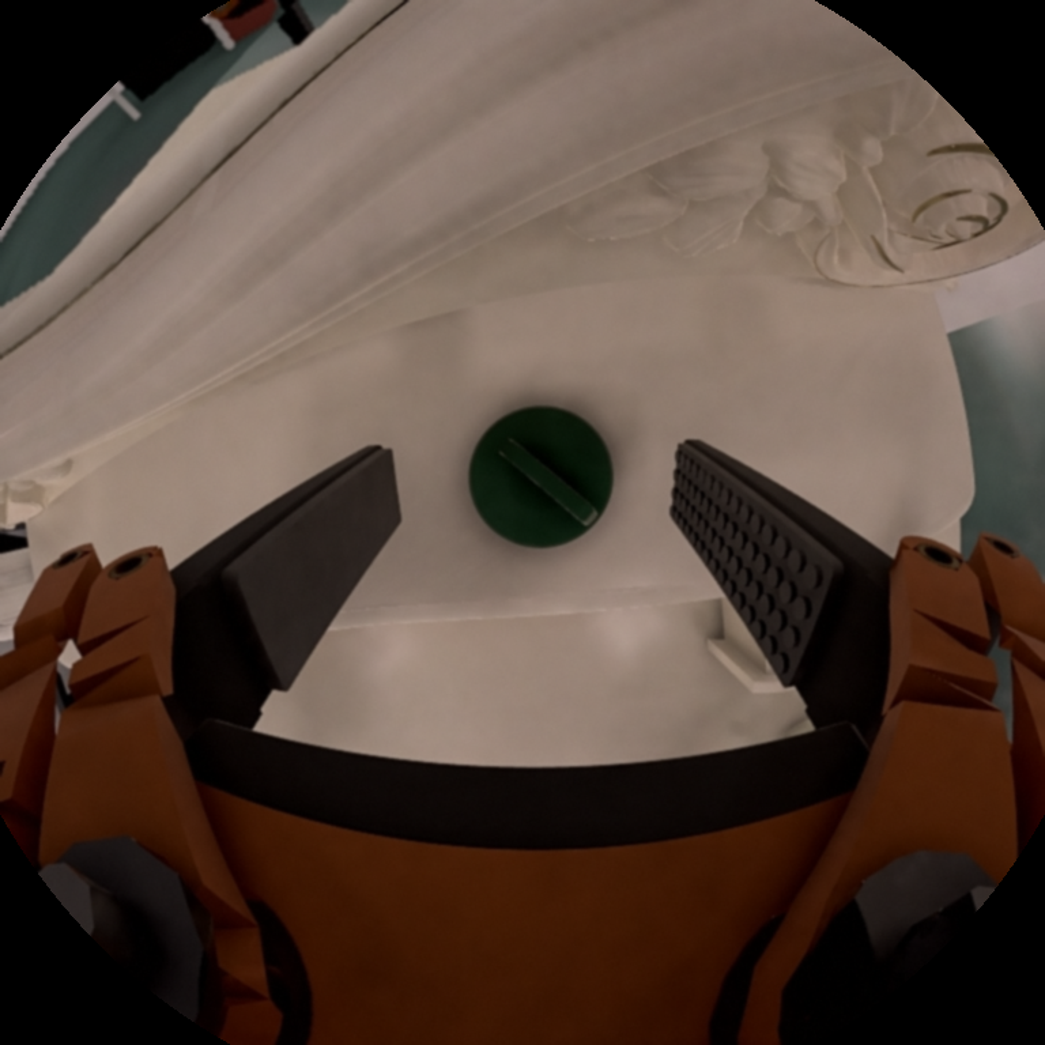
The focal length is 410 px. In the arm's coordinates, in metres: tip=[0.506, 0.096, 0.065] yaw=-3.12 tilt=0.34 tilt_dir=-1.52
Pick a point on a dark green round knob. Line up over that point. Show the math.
Dark green round knob: pixel (519, 489)
Spot straight below the gripper: (535, 474)
Gap right in the image ≈ -0.006 m
Gap up in the image ≈ -0.005 m
Image right, in the arm's axes = (cos(yaw), sin(yaw)) = (cos(-3.12), sin(-3.12)) = (-1.000, -0.022)
Image up, in the arm's axes = (-sin(yaw), cos(yaw)) = (0.022, -1.000)
Move = gap right × image right + gap up × image up = -0.006 × (-1.000, -0.022) + (-0.005) × (0.022, -1.000) = (0.006, 0.005) m
Goal = tip + move = (0.506, 0.096) + (0.006, 0.005) = (0.512, 0.101) m
Length of the move = √(0.006² + 0.005²) = 0.008 m
Lined up before the move (within 0.02 m)? 0.008 < 0.02, so yes
